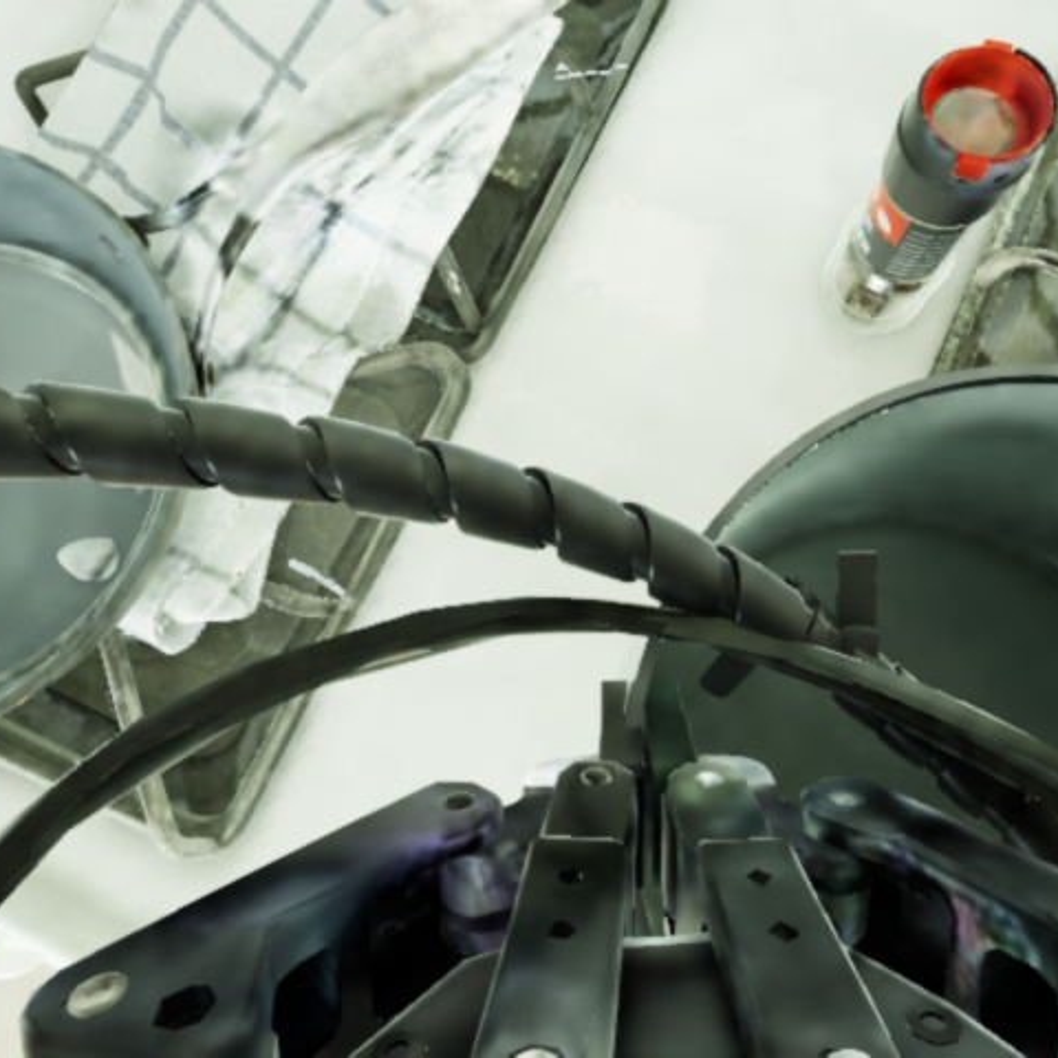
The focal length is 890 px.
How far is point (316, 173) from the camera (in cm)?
33.8
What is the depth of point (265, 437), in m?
0.113
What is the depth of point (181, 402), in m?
0.113
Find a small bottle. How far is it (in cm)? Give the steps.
Location: (865, 281)
Edges: (842, 321), (1023, 50)
Apparent size = sqrt((1023 - 842)^2 + (321 - 50)^2) = 326 px
True size: about 11.7 cm
Distance = focal length * true size / apparent size = 890 * 11.7 / 326 = 31.9 cm
